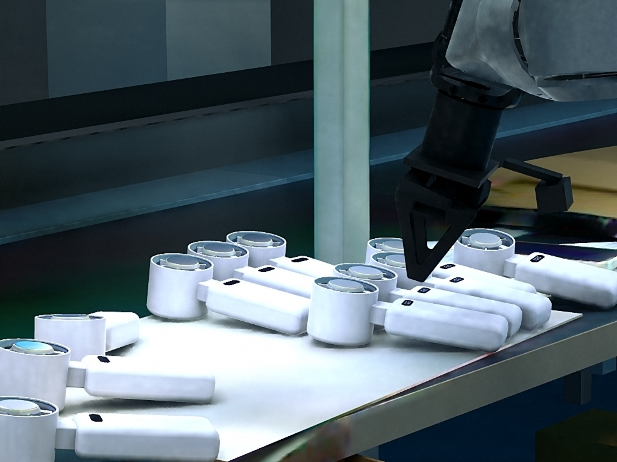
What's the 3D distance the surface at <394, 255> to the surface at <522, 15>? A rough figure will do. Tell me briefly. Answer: About 0.6 meters apart.
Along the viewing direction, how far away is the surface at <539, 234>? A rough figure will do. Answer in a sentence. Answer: The camera is 2.4 meters from the surface at <539, 234>.
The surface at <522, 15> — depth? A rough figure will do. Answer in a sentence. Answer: The depth is 1.5 meters.
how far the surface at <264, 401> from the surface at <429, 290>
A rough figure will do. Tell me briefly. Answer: Around 0.3 meters.
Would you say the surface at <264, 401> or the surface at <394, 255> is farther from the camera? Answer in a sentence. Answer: The surface at <394, 255> is the more distant one.
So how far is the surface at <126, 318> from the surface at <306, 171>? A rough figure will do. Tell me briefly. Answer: Just about 1.0 meters.
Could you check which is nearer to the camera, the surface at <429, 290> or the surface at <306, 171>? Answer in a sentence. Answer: The surface at <429, 290> is nearer.
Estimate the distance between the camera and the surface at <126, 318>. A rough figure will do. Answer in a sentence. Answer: Its depth is about 1.9 meters.
